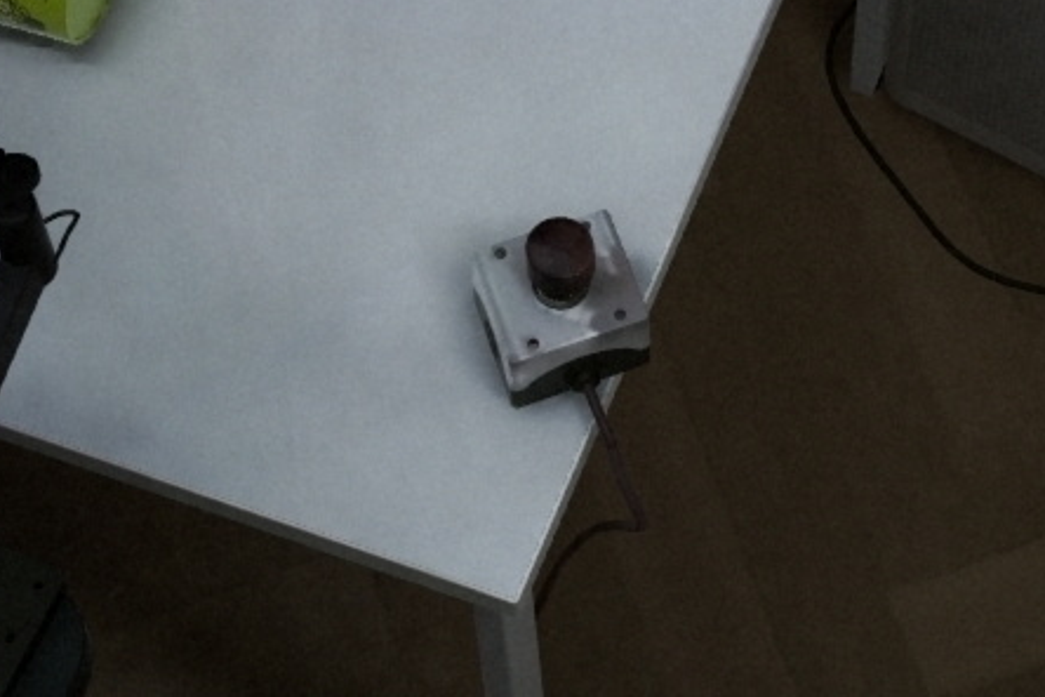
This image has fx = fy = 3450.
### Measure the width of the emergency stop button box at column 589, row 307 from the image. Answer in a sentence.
Edge to edge, the emergency stop button box at column 589, row 307 spans 0.09 metres.

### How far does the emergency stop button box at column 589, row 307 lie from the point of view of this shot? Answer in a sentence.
The camera sees the emergency stop button box at column 589, row 307 at a depth of 1.87 metres.

